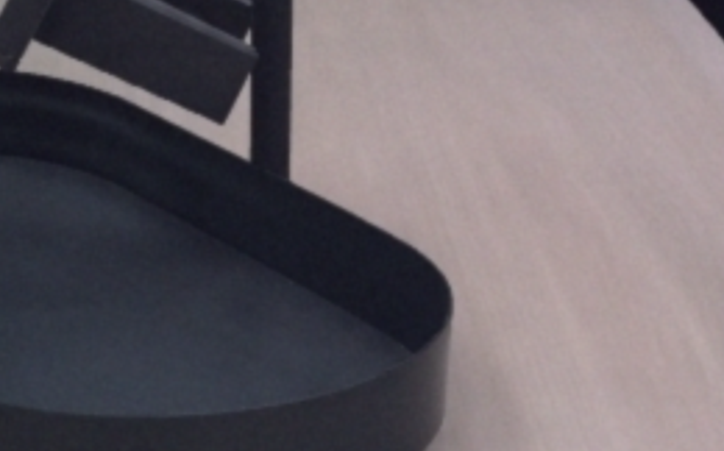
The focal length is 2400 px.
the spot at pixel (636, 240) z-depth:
76.6 centimetres
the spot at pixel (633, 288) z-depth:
72.7 centimetres
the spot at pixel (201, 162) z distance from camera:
74.9 centimetres
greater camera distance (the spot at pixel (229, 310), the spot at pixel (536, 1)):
the spot at pixel (536, 1)
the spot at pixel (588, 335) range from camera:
69.1 centimetres
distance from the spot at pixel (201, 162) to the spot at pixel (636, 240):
14.1 centimetres
